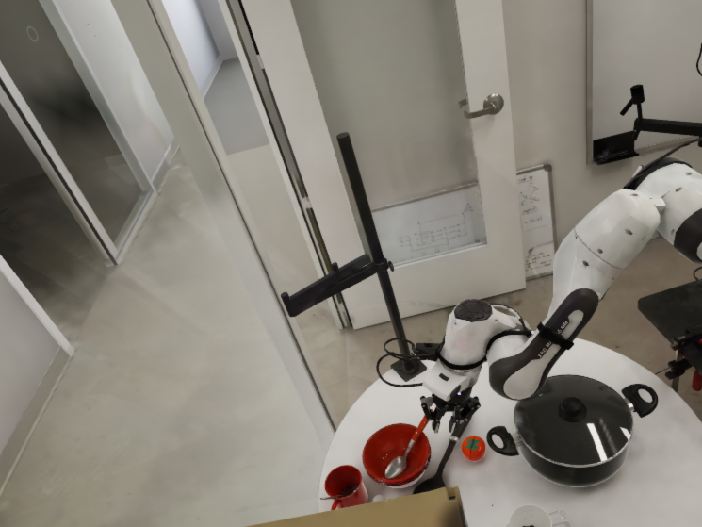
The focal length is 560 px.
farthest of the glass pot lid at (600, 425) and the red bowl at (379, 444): red bowl
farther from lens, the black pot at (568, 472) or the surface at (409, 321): surface at (409, 321)
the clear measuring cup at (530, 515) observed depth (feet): 3.6
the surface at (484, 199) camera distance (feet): 8.4
